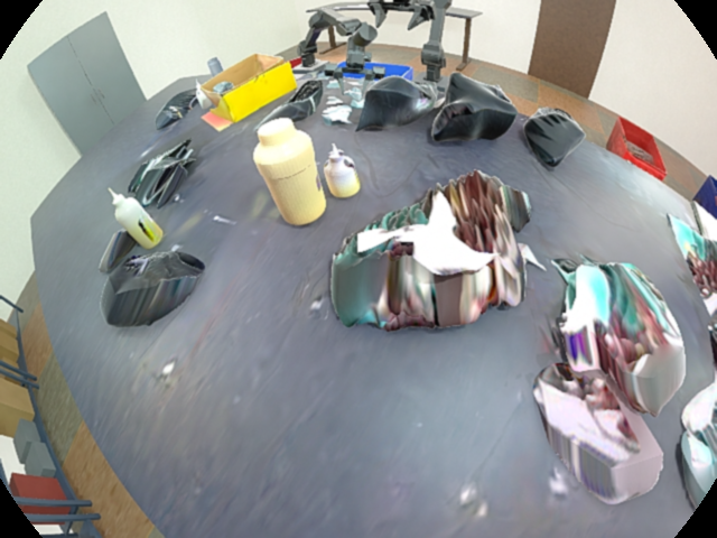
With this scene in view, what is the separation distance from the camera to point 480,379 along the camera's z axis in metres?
0.376

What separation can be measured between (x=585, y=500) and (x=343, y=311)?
519 mm

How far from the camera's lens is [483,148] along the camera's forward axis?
2.153 ft

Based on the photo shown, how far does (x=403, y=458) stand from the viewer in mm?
330

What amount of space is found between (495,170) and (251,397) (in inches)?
27.34

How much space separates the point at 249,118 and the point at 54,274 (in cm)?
91.1

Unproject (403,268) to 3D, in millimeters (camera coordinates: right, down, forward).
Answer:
(64, -1, 403)

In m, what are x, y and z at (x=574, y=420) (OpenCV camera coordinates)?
(0.324, 0.228, 0.300)

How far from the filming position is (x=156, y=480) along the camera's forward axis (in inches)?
12.28

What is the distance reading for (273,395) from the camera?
395 mm

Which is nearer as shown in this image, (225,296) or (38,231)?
(225,296)

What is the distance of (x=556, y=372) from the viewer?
1.167 feet

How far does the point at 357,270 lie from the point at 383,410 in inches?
8.30

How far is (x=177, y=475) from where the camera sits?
0.321 meters

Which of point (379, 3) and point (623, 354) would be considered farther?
point (379, 3)

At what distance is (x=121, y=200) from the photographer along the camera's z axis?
466mm
